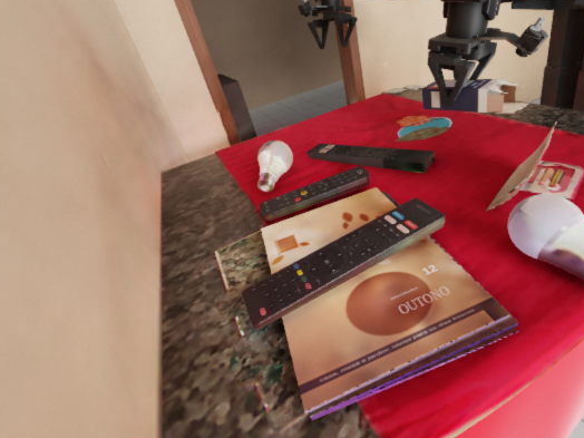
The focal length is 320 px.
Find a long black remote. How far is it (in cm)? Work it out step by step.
Location: (360, 252)
Opposite edges: (247, 311), (433, 208)
Span in the image = √((433 - 247)² + (311 - 208)²) = 213 px
Real span ≈ 21.0 cm
Distance = focal length · real span / span in the image = 320 · 21.0 / 213 = 31.5 cm
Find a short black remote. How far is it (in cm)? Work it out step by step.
Location: (285, 202)
Opposite edges: (260, 213), (369, 173)
Span in the image = √((369 - 260)² + (213 - 173)²) = 116 px
Real span ≈ 16.4 cm
Distance = focal length · real span / span in the image = 320 · 16.4 / 116 = 45.2 cm
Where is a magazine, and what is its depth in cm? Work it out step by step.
Location: (408, 284)
Opposite edges: (292, 360), (470, 275)
Span in the image = √((470 - 292)² + (360 - 275)²) = 197 px
Real span ≈ 16.4 cm
Distance = focal length · real span / span in the image = 320 · 16.4 / 197 = 26.6 cm
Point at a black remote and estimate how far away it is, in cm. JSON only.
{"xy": [386, 159], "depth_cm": 49.0}
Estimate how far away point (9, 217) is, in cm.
17.1
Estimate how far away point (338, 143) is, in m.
0.630
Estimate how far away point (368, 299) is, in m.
0.276
